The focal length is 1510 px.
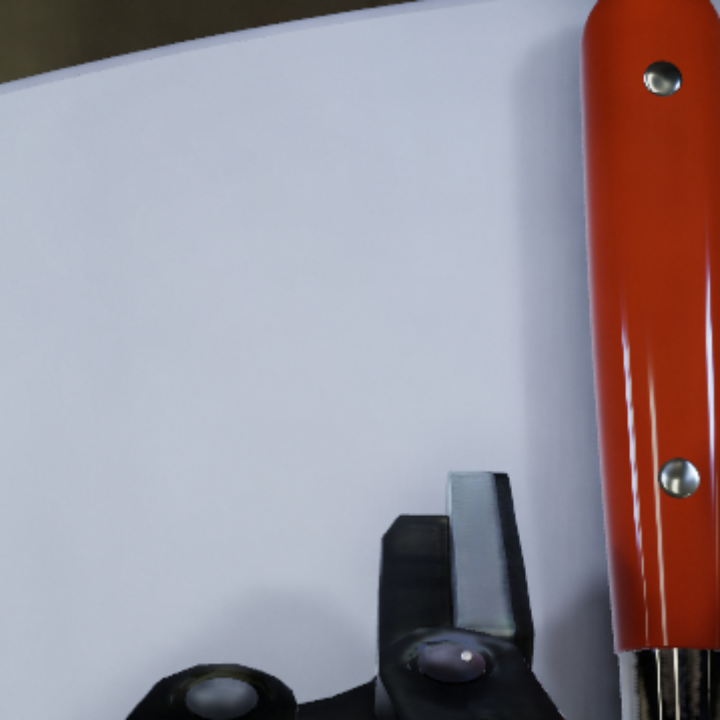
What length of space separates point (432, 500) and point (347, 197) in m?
0.042

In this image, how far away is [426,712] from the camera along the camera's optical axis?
11.3 centimetres

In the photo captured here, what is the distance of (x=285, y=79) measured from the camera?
20.2 cm

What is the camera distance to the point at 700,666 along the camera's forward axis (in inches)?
6.60

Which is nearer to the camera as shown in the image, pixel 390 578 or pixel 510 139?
pixel 390 578

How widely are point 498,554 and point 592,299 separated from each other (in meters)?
0.053

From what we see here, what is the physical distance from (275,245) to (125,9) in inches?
34.69

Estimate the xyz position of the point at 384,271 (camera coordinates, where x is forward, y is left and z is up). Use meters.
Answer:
(0.194, -0.003, 0.011)

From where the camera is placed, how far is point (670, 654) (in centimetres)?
16.8

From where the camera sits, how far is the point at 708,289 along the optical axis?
0.180m

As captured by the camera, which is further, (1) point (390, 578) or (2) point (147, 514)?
(2) point (147, 514)

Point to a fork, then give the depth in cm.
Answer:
[674, 408], 17.6 cm

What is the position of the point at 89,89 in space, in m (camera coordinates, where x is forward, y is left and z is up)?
(0.202, 0.036, 0.036)

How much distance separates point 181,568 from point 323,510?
1.9 centimetres

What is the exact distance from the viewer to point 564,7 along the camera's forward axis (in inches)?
8.08

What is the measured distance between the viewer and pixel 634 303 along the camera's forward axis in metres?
0.180

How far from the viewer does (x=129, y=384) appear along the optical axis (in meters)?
0.190

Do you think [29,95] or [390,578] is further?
[29,95]
